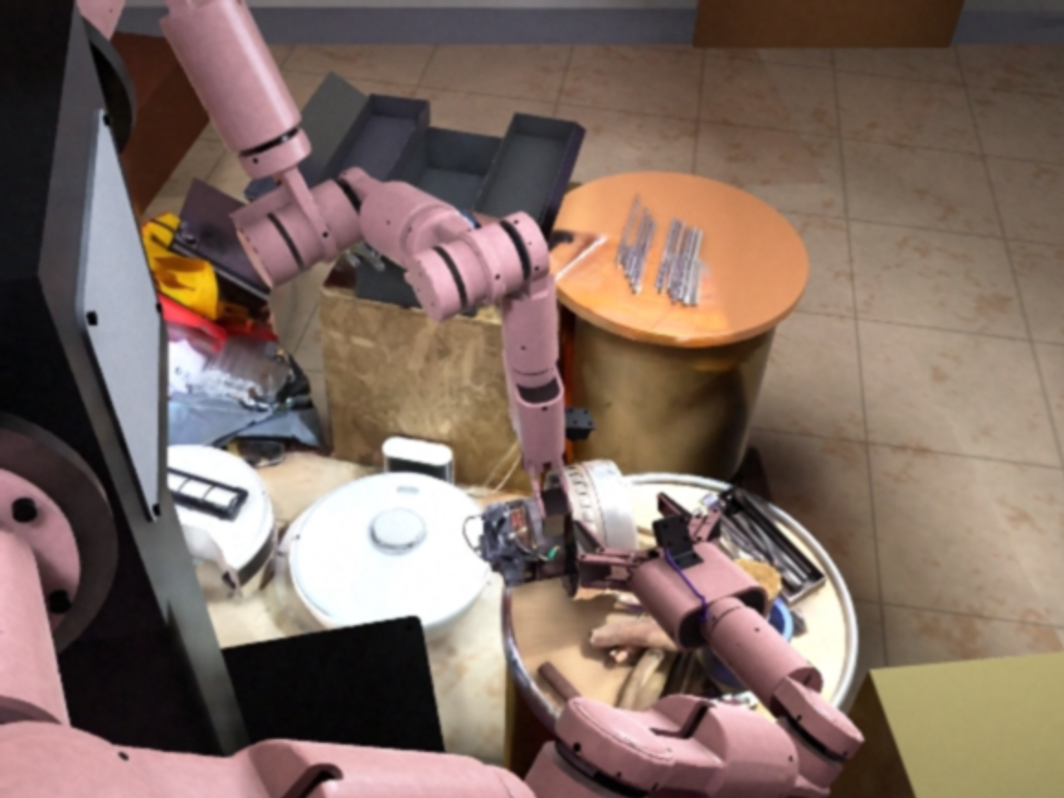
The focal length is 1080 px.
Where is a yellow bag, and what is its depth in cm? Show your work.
Location: (186, 285)
Endpoints: (168, 295), (211, 262)
Size in the image = sqrt((211 - 168)^2 + (295 - 262)^2) = 54 px
Real size: about 10.2 cm
Depth = focal length * real size / size in the image = 1080 * 10.2 / 54 = 204.0 cm
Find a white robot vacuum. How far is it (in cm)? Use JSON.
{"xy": [237, 554], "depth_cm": 181.5}
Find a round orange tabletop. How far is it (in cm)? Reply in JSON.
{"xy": [734, 260], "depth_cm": 176.8}
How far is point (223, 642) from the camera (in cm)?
180.1
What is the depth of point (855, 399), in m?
2.317
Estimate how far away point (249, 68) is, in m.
0.932
